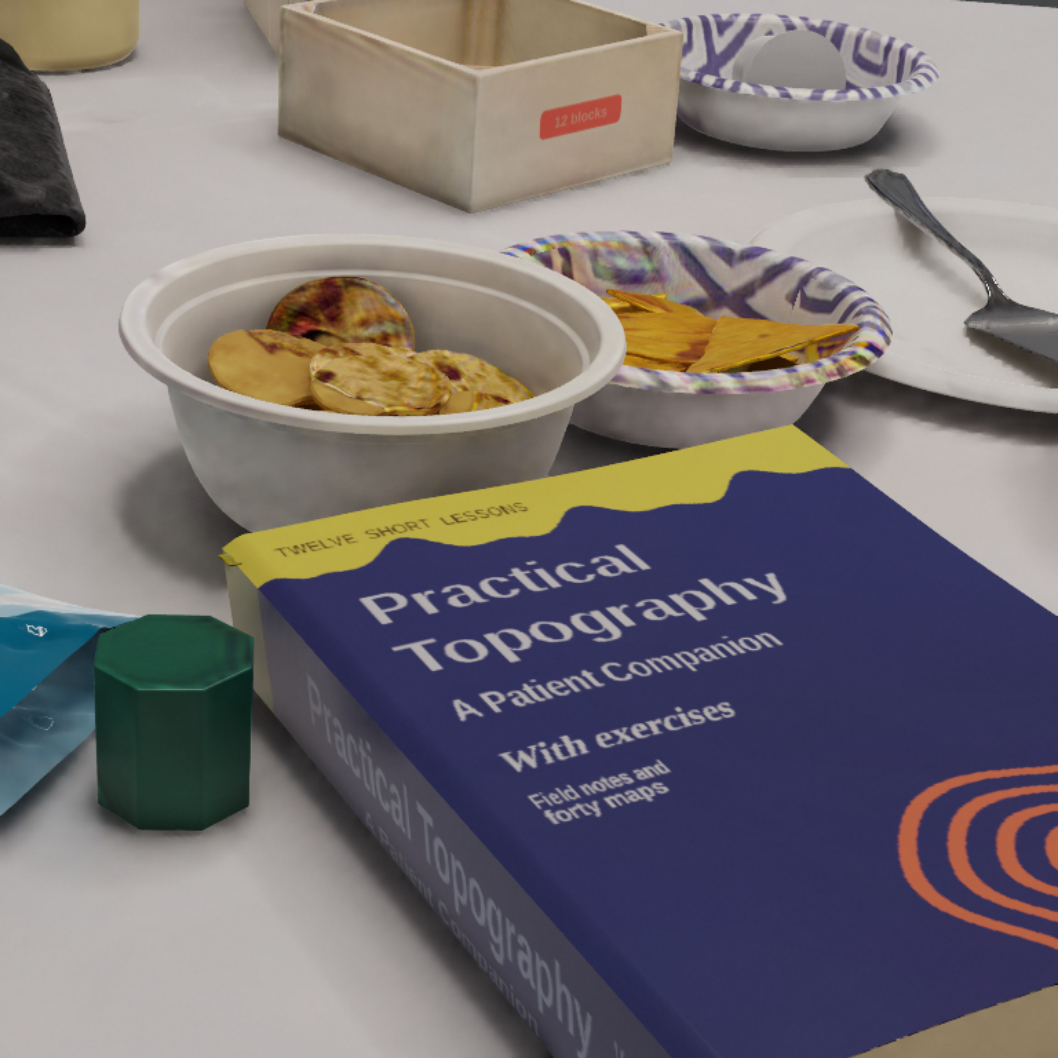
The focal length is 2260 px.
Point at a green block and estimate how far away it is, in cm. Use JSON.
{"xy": [179, 721], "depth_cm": 53.8}
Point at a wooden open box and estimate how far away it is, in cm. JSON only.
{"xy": [536, 128], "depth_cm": 98.2}
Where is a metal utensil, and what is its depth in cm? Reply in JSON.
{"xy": [891, 188], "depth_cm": 97.8}
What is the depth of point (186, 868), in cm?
53.9
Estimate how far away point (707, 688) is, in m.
0.544
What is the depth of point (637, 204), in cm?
100.1
